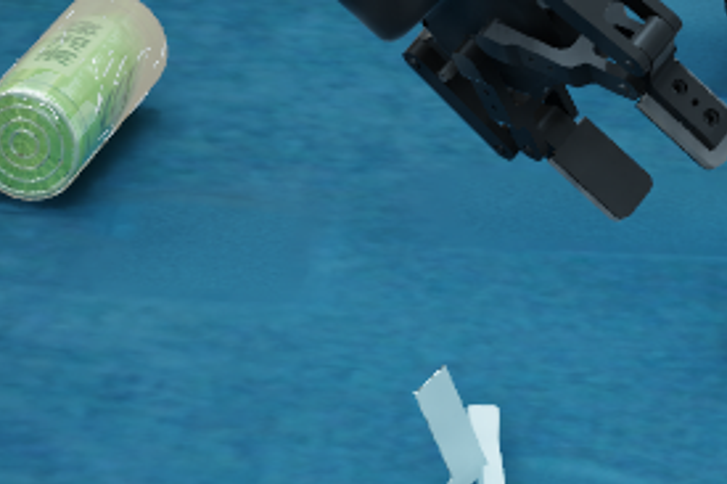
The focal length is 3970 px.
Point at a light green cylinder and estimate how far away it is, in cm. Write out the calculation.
Location: (40, 115)
Edges: (23, 54), (110, 135)
Span in the image = sqrt((110 - 23)**2 + (135 - 54)**2) = 119 px
Real span ~ 5.5 cm
Depth = focal length * real span / span in the image = 3970 * 5.5 / 119 = 183.5 cm
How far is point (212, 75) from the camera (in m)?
1.991
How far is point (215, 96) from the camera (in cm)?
196.7
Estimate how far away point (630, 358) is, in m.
1.727
